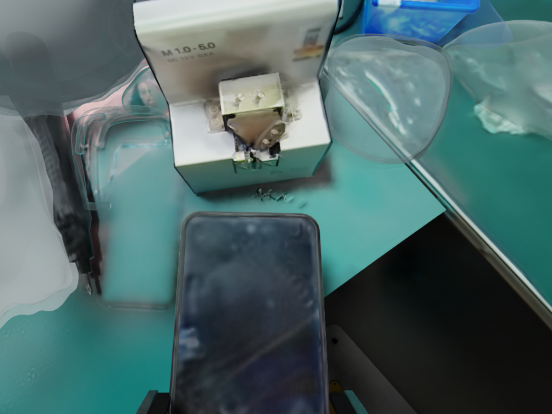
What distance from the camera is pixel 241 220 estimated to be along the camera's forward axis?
162 mm

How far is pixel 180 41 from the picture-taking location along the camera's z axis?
0.575ft

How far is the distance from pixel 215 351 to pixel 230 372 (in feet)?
0.041

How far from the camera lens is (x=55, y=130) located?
10.47 inches

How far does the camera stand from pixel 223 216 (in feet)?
0.529

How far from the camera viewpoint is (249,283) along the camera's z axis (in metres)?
0.152

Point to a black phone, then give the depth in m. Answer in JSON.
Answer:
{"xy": [250, 316], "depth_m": 0.147}

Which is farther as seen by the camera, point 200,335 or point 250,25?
point 250,25

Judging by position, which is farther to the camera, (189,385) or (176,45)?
(176,45)

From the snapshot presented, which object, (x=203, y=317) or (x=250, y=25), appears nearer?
(x=203, y=317)

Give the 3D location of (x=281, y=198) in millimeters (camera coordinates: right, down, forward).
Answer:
(3, -8, 293)

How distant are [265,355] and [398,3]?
1.095 feet

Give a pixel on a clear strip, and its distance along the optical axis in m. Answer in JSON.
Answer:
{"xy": [154, 111], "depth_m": 0.289}

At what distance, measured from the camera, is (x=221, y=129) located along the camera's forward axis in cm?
22.2

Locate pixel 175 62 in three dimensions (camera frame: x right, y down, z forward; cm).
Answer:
(-6.9, -9.6, 18.9)

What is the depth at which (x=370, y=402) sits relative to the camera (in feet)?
2.958

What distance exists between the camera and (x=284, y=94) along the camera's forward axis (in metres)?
0.232

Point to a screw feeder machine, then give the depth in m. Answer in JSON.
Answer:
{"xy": [215, 71], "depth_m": 0.204}

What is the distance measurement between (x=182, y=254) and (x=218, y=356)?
0.183 feet

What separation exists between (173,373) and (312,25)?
0.707 ft
